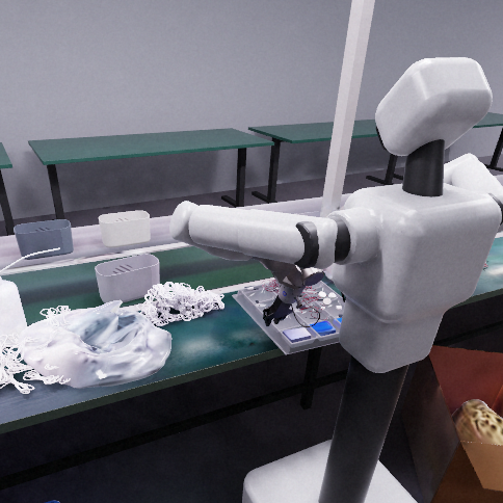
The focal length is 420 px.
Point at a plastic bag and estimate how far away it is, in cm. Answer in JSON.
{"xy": [82, 349], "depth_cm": 108.8}
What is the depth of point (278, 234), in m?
0.752
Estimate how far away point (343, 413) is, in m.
1.082
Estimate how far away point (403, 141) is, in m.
0.752
